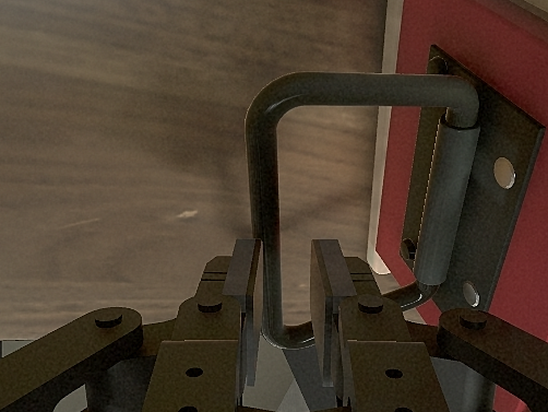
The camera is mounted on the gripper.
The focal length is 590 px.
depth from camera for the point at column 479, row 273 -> around 16.6cm
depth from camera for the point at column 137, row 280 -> around 22.1cm
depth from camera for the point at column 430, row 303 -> around 20.3cm
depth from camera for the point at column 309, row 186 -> around 22.2cm
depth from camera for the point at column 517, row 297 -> around 15.4cm
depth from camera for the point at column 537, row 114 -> around 13.2cm
